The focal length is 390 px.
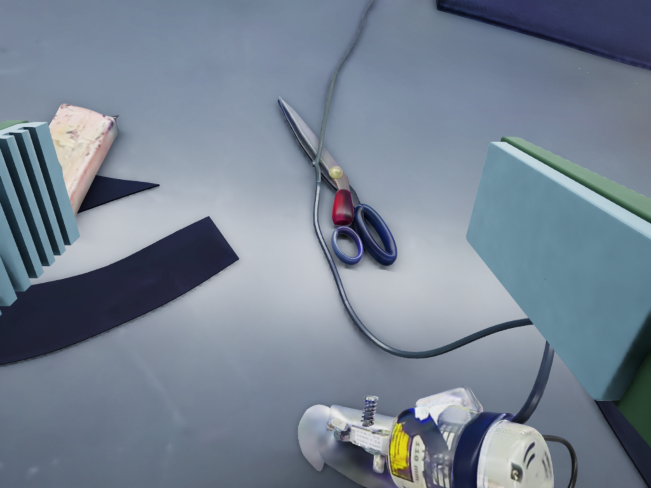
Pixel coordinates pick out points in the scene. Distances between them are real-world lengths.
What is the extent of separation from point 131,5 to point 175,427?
573 mm

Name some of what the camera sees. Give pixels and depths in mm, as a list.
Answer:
- curved dark fabric strip [129,281]: 419 mm
- power cord [372,339]: 451 mm
- scissors [346,203]: 505 mm
- electric fabric cutter [416,438]: 297 mm

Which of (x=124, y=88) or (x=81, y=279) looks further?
(x=124, y=88)

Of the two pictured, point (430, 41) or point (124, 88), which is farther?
point (430, 41)

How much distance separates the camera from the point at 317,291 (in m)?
0.471

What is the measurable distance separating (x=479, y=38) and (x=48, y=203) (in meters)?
0.853

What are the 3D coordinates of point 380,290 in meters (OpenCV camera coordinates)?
(0.069, 0.058, 0.493)

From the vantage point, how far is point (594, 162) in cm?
69.4

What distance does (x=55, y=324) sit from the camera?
0.386 meters

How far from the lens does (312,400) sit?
0.422 m

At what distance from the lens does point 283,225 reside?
0.494 metres

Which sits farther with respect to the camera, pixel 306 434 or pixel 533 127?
pixel 533 127

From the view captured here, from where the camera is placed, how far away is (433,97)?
0.655 meters

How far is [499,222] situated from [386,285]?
428mm

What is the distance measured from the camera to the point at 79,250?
0.422 m

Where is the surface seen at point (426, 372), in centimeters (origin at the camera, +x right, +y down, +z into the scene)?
(11.9, 15.2, 46.6)

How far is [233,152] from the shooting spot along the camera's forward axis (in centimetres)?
51.7

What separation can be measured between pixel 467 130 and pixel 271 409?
0.516 meters
